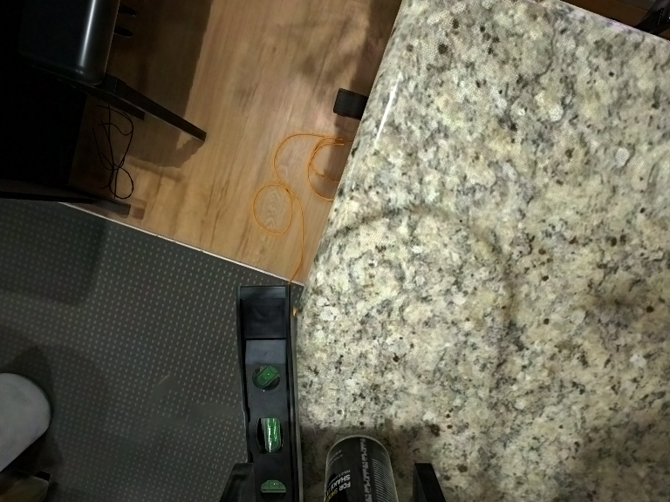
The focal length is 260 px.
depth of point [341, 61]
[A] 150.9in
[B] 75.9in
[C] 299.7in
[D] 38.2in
[D]
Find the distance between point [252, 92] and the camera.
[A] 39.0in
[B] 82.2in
[A]
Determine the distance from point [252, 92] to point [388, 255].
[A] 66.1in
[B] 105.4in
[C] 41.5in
[C]
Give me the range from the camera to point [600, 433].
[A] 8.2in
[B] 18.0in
[A]
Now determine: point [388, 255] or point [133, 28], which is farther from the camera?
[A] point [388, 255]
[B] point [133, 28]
[B]
